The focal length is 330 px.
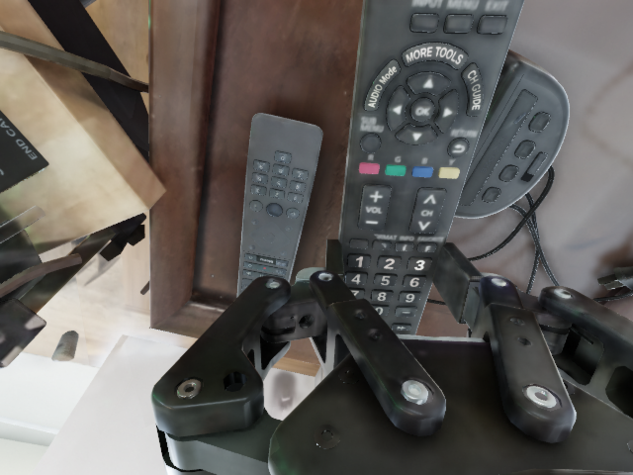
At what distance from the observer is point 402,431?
6.6 centimetres

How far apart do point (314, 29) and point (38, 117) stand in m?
0.160

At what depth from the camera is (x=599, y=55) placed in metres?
0.200

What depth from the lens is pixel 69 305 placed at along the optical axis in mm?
1315

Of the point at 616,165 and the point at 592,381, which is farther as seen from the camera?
the point at 616,165

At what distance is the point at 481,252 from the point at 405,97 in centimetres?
20.8

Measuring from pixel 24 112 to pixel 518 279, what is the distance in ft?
1.221

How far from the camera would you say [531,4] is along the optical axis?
0.187 m

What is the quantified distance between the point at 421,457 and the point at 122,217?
0.211 metres

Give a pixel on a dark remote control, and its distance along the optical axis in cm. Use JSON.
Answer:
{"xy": [280, 200], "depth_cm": 23.7}

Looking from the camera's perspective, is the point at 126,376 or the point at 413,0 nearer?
the point at 413,0

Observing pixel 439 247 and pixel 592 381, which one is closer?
pixel 592 381

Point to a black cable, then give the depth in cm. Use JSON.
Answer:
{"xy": [632, 281], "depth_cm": 27.3}

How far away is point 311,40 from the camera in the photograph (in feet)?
0.660

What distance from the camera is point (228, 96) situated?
0.726ft

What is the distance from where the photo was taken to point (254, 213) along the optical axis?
0.245 meters

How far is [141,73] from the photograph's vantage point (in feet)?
2.707

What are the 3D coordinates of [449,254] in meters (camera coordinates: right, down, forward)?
(0.058, 0.008, 0.146)

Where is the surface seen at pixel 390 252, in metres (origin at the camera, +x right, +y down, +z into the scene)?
(0.035, 0.007, 0.157)
